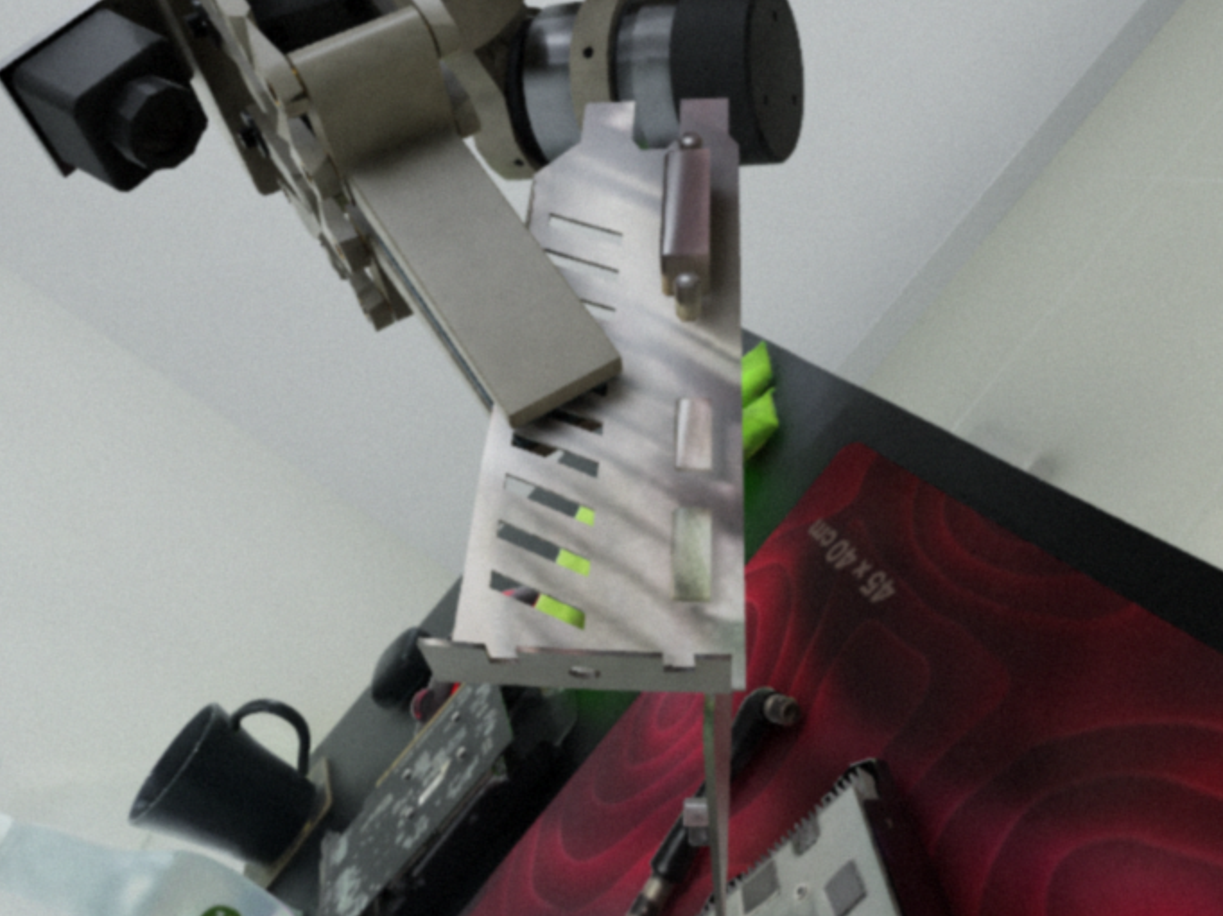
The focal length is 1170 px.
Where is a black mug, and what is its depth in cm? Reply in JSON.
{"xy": [199, 795], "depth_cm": 81.3}
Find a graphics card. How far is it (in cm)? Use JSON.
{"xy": [434, 816], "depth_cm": 62.4}
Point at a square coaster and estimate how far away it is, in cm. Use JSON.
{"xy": [269, 879], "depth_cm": 84.3}
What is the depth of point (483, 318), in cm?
18.9
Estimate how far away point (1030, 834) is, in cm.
36.1
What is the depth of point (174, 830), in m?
0.821
